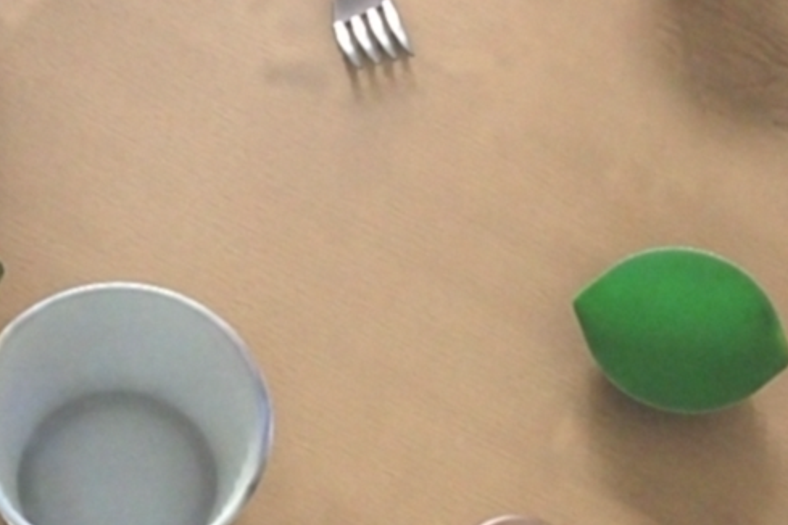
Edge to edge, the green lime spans 7.3 cm.
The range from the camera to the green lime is 69.4 cm.
